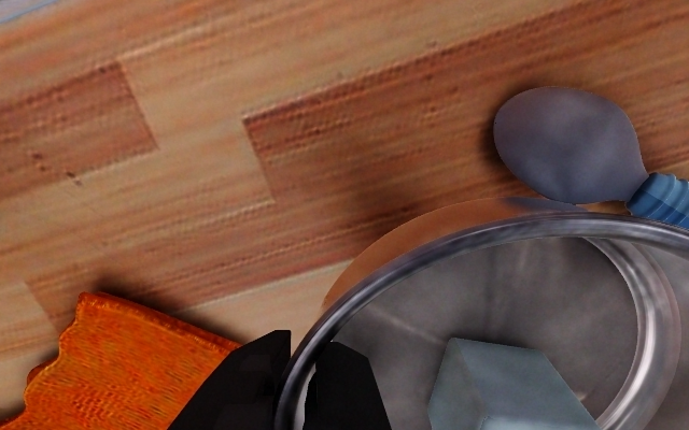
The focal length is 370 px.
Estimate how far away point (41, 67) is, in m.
0.12
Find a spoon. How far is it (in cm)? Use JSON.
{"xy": [572, 167], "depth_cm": 11.4}
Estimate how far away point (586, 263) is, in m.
0.09
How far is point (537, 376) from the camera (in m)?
0.08
